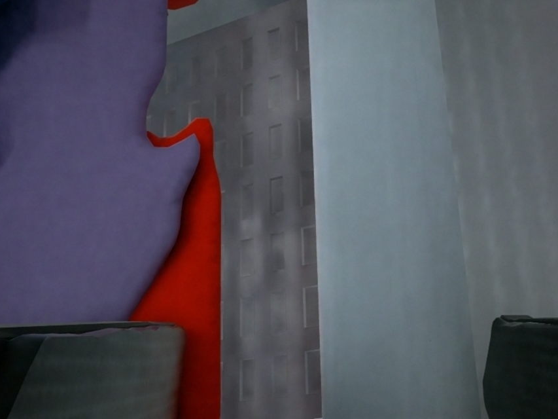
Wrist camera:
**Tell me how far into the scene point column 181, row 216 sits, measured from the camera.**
4 inches

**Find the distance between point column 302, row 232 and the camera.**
8 inches

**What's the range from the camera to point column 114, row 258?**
4 inches

